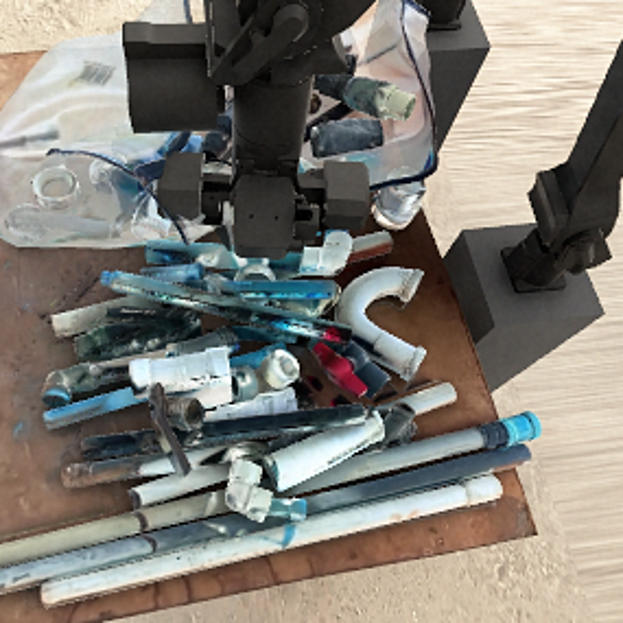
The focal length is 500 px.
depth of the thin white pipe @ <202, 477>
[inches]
Its depth is about 18.6 in.

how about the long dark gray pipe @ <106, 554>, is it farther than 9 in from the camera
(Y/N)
Y

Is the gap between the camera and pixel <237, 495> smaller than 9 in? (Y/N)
N

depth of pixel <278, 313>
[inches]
It's roughly 21.1 in from the lens.

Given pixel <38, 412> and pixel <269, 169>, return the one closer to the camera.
Pretty sure it's pixel <269, 169>.

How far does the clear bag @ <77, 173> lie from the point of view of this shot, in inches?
It's about 18.0 in away.

